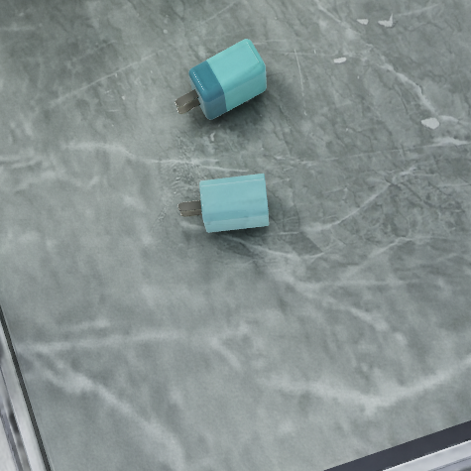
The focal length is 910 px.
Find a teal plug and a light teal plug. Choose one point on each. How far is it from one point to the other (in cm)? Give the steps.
Teal plug: at (236, 81), depth ~ 59.7 cm
Light teal plug: at (234, 197), depth ~ 58.1 cm
Difference across the image ~ 7.8 cm
Depth difference = 59.7 - 58.1 = 1.6 cm
Total distance = sqrt(difference across the image**2 + depth difference**2) = sqrt(7.8**2 + 1.6**2) = 8.0 cm
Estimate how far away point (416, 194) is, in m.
0.61
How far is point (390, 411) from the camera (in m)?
0.59
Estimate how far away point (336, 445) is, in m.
0.59
